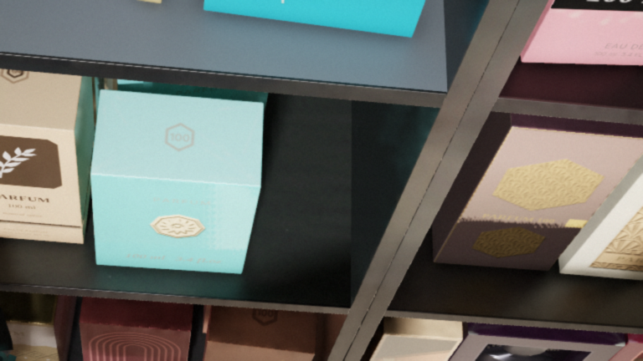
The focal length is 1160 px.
Based on this photo, what's the distance between the turquoise box at pixel (x=173, y=173) and the spot at (x=352, y=310)? A rough figure will do.
7 inches.
Compare the depth of the spot at (x=552, y=154) and the spot at (x=544, y=5). Which is farther?
The spot at (x=552, y=154).
How far away does the spot at (x=641, y=189) sit from the point where this was shot? A rough figure will do.
28 inches.
What distance is the spot at (x=79, y=178) from the camera at? A rough figure will do.
28 inches.
Can you tell if the turquoise box at pixel (x=173, y=173) is more than 49 inches away from the camera? (Y/N)
N.
Looking at this photo, what's the depth of the spot at (x=352, y=310)? A rough figure will do.
31 inches.
Which is more close to camera, the spot at (x=180, y=175) or the spot at (x=9, y=312)?
The spot at (x=180, y=175).
How far would I have to move to get from the spot at (x=552, y=154) to the spot at (x=641, y=189) in a straight line? A rough figure will do.
3 inches.
